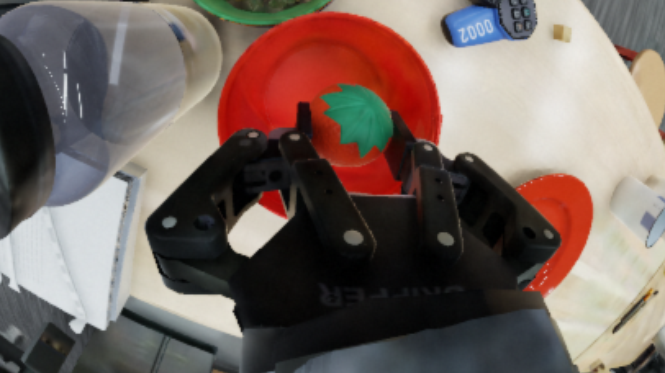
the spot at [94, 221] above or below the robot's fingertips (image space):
below
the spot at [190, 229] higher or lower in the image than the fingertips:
lower
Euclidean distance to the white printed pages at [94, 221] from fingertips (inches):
10.2
